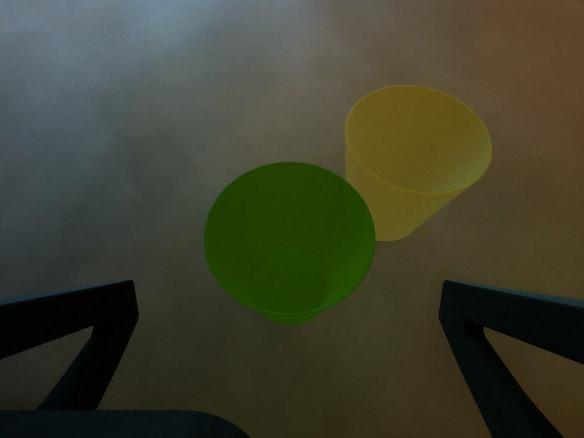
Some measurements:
Of the point at (78, 410) and the yellow cup at pixel (433, 136), which is a longer way from the camera? Tell me briefly.
The yellow cup at pixel (433, 136).
What's the distance to the green cup at pixel (277, 221) from the camera position? Tell me briefly.
I'd estimate 0.207 metres.
Measure the straight-line distance from the yellow cup at pixel (433, 136) to the green cup at pixel (277, 221). Tell me briefly.
Somewhere around 0.117 metres.
For the point at (551, 342) and the point at (103, 320), which is farther from the camera? Tell me briefly.
My answer is the point at (103, 320).
